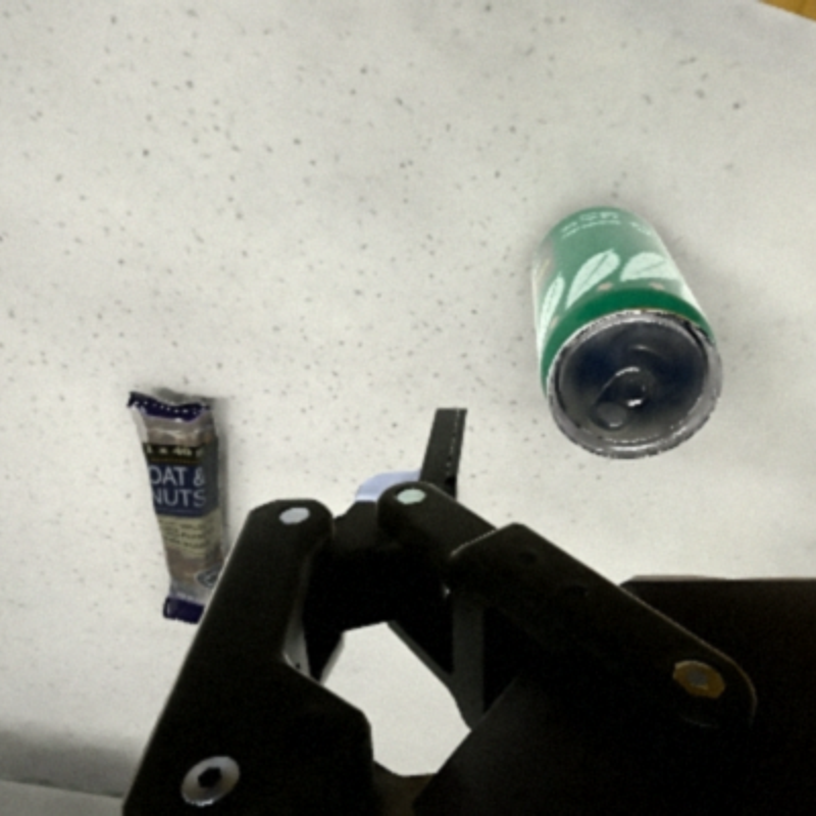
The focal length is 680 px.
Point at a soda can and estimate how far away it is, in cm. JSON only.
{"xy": [631, 374], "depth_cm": 20.8}
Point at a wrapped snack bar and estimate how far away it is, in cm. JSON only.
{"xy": [186, 490], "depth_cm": 34.4}
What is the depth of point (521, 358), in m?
0.322
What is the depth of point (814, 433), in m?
0.342
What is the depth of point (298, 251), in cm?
29.6
